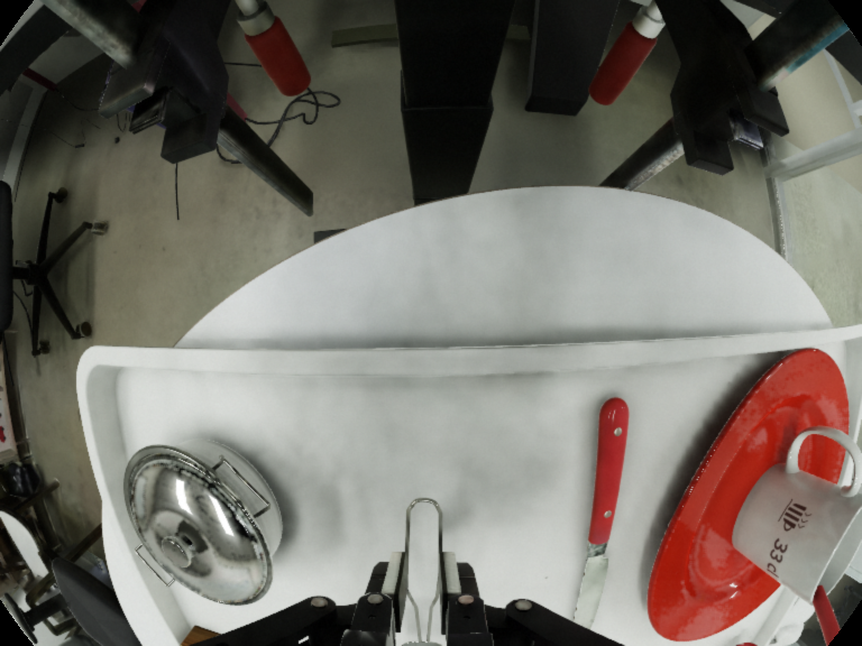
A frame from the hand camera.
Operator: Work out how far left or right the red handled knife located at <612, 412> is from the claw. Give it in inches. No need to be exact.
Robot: right by 4
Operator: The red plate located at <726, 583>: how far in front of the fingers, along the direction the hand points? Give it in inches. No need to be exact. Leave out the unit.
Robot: 2
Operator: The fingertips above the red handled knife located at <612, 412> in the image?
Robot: no
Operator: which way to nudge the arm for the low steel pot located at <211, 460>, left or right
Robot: left
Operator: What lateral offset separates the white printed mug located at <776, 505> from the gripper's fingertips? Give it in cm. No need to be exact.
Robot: right by 24
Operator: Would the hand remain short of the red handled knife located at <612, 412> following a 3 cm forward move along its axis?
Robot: no
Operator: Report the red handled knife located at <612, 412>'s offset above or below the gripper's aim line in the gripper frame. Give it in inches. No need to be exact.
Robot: up by 3
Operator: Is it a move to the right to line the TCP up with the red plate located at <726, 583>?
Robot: yes
